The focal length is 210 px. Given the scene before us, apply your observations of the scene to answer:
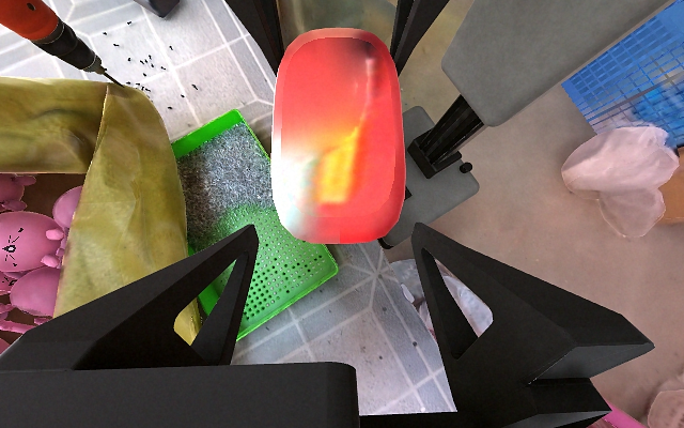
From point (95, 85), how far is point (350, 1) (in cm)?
63.1

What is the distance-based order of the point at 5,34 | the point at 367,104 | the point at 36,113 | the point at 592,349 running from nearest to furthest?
1. the point at 592,349
2. the point at 367,104
3. the point at 36,113
4. the point at 5,34

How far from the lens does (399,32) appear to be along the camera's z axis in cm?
14.5

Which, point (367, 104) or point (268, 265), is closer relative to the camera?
point (367, 104)

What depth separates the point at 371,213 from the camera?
0.123m

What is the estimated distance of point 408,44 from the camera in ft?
0.421

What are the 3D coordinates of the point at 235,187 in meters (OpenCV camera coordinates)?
(-0.138, -0.034, 0.269)

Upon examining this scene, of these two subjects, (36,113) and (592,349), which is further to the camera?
(36,113)

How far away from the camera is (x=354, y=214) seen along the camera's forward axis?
4.82 inches

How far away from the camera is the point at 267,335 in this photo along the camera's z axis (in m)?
0.257

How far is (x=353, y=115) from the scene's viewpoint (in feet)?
0.433

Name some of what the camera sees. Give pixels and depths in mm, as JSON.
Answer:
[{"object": "red rounded block", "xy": [331, 128], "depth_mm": 131}]

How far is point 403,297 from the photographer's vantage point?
26.7cm

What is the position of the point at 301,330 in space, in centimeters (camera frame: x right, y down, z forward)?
(-5.0, 14.6, 26.1)

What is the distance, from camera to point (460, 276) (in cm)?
7.7

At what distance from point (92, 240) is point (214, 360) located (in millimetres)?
207

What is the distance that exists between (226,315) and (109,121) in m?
0.236

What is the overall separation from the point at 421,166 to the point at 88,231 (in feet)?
2.868
